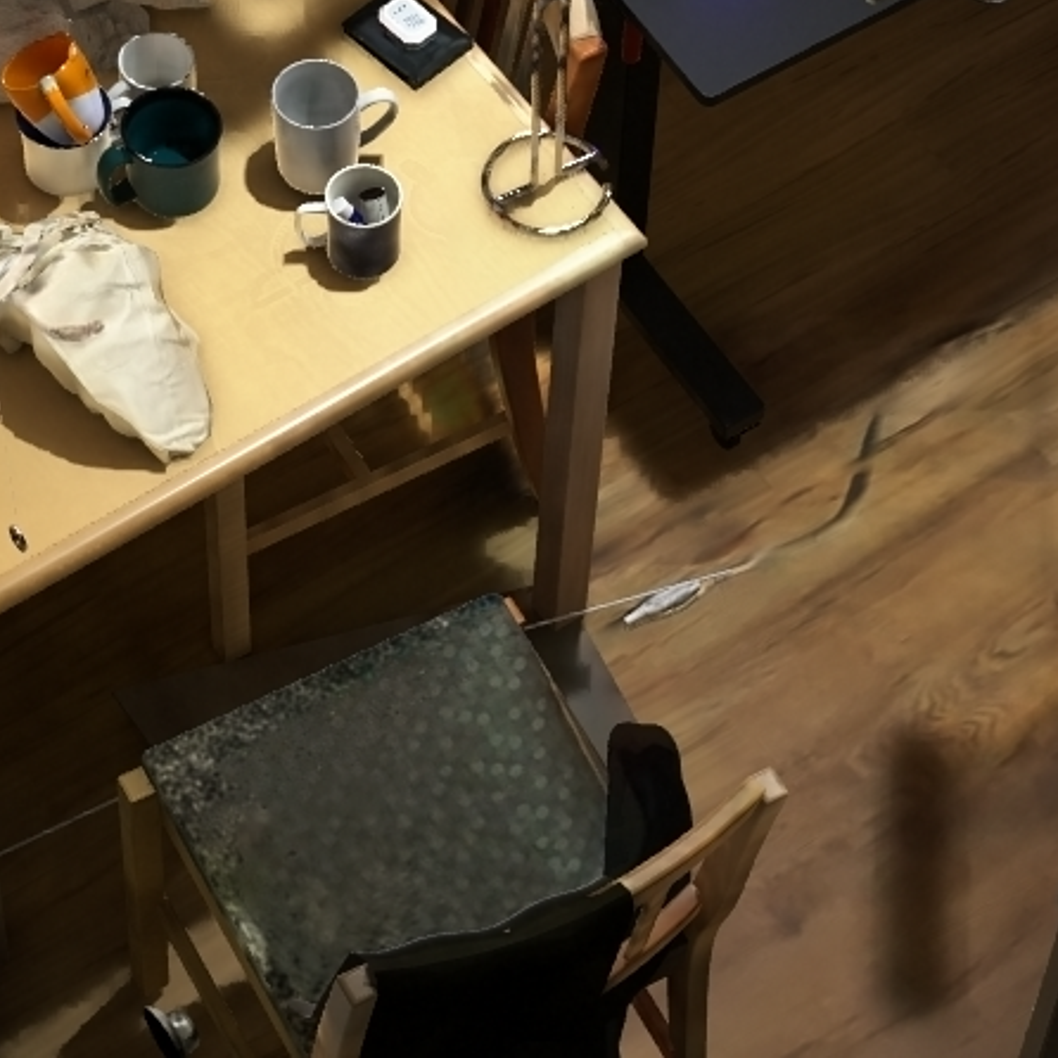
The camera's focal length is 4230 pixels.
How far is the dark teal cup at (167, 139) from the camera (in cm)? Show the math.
Physical size ≈ 13.0 cm
Edges: (149, 211), (180, 88)
Size in the image = √((180 − 149)² + (211 − 88)²) = 127 px
Distance = focal length × physical size ÷ size in the image = 4230 × 13.0 ÷ 127 = 433.0 cm
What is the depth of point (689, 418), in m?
5.137
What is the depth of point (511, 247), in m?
4.317
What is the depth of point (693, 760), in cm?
487.6
